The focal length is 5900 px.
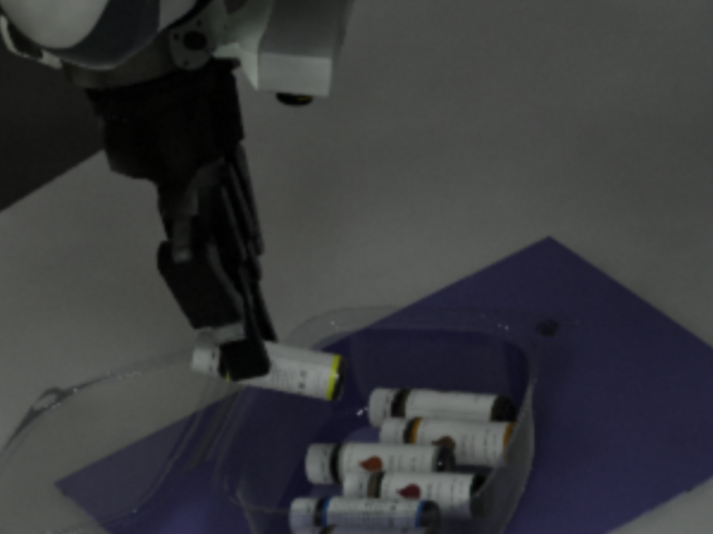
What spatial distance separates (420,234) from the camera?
11.026 ft

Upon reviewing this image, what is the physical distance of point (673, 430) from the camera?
123.99 inches

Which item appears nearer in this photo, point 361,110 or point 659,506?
point 659,506

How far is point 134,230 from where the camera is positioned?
342.0 centimetres

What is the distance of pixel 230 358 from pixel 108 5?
30.6 centimetres

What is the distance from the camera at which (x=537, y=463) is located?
123.85 inches

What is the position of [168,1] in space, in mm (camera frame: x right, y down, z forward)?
(-89, -126, 2797)

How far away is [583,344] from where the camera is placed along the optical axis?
3.23 metres

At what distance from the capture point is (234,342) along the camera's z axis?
301.8cm

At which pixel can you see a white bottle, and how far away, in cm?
(294, 363), 302.9 cm

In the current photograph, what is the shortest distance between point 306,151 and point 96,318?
0.19 m

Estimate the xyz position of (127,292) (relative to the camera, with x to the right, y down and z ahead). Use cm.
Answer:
(-13.1, 1.4, 336.5)

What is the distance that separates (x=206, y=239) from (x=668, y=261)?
42.3 cm

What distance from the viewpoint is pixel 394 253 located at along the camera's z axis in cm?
334.9

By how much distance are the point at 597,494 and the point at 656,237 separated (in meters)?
0.25

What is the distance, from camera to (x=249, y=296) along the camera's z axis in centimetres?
300.4
